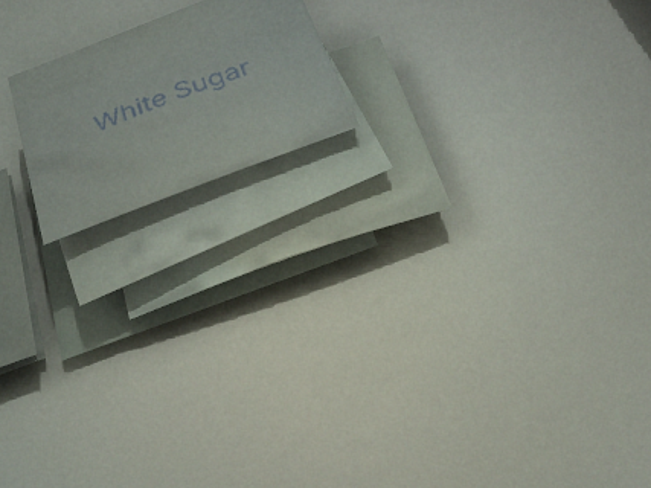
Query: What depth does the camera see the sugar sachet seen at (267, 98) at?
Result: 256 millimetres.
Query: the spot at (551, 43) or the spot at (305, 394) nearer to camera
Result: The spot at (305, 394).
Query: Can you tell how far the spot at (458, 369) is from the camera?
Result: 233 millimetres.
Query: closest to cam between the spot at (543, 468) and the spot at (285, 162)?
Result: The spot at (543, 468).
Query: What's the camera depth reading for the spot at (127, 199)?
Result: 250 millimetres.
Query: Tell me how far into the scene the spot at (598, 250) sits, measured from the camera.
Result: 241 millimetres.
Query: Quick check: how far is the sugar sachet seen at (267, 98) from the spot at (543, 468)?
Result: 90 millimetres.
